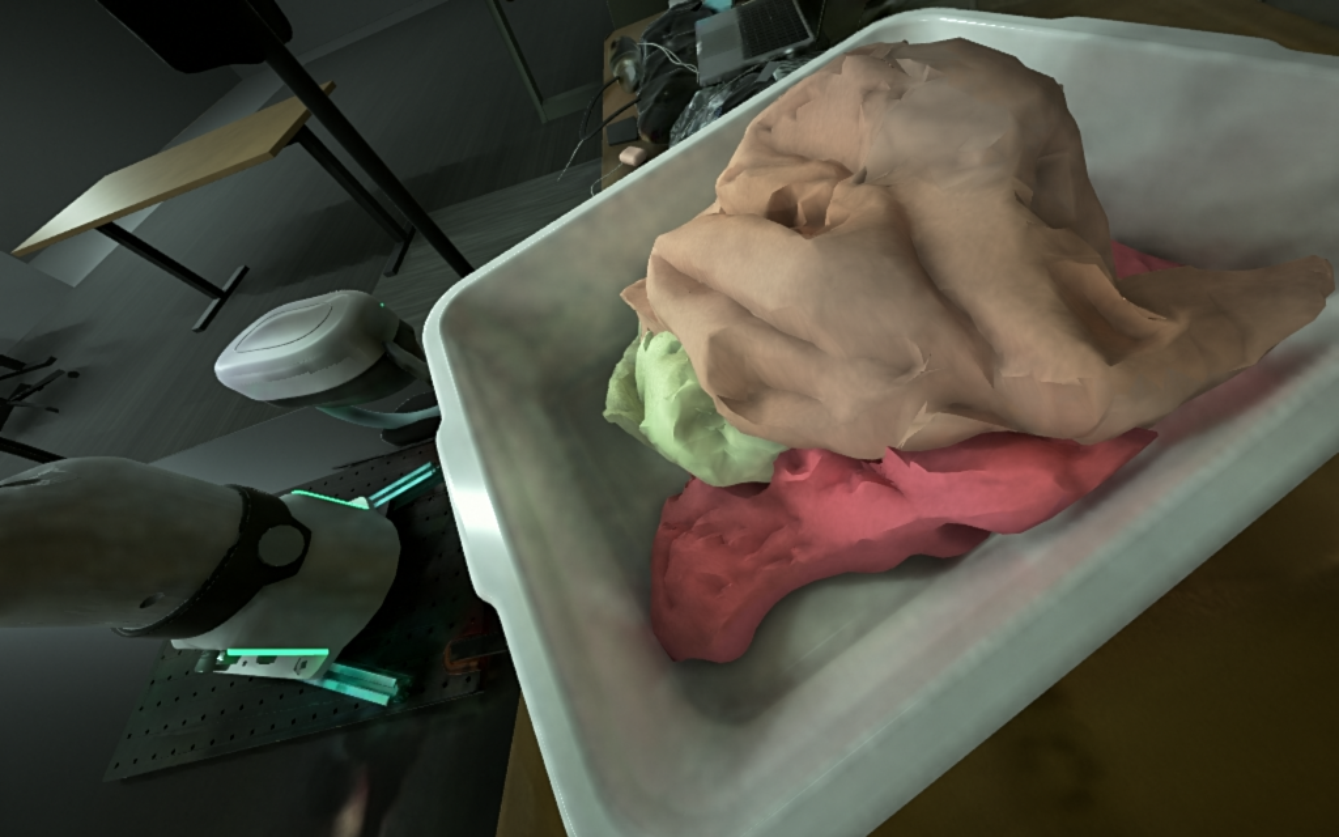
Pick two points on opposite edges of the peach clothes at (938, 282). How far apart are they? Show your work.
Real size ≈ 16.4 cm
Edge pixels: (737, 148), (1154, 426)
Size in pixels = √((1154 - 737)² + (426 - 148)²) = 501 px
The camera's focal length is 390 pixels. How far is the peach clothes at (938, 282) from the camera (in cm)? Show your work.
Depth = focal length · real size / size in pixels = 390 · 16.4 / 501 = 12.8 cm
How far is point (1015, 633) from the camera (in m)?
0.089
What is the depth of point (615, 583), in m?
0.186
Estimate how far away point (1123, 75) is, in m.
0.180
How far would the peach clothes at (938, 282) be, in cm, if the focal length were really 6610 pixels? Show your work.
Depth = focal length · real size / size in pixels = 6610 · 16.4 / 501 = 216.4 cm
